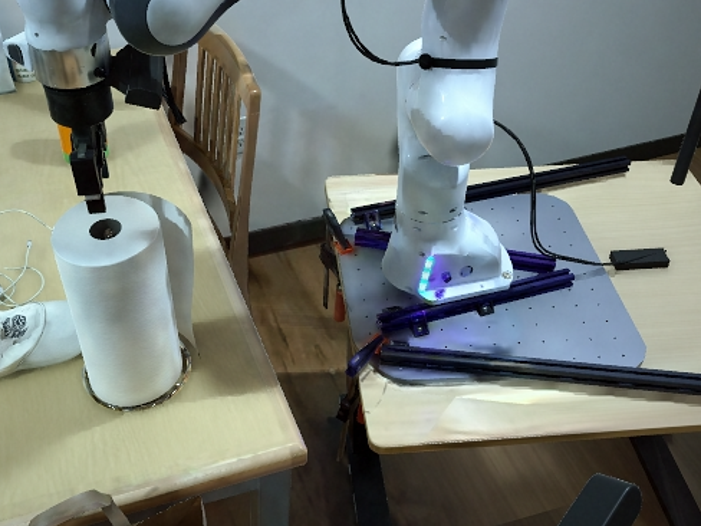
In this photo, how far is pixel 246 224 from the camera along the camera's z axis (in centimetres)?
196.0

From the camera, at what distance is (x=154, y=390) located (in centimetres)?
125.0

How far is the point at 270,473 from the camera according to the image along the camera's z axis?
1.217m

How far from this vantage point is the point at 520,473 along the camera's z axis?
6.980 ft

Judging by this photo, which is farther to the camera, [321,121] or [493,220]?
[321,121]

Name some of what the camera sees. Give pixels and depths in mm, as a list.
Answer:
- white paper towel roll (142, 240): 1099 mm
- brown paper bag (190, 516): 1100 mm

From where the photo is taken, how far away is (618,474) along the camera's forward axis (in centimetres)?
213.7

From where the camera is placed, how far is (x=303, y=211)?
8.898 ft

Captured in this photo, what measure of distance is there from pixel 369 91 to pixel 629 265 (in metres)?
1.153

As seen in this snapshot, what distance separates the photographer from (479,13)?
1157 mm

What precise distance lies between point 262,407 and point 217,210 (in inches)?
54.43

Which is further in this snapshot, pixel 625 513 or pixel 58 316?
pixel 58 316

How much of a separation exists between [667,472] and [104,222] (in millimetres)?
1491

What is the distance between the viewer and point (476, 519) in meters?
2.024

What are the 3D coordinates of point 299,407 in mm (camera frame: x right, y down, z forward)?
(-133, 375, 2256)

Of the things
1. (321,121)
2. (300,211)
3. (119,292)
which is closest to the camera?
(119,292)

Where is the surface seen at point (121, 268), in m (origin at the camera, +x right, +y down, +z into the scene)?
(-0.287, 0.006, 1.076)

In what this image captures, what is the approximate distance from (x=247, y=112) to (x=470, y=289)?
2.113 ft
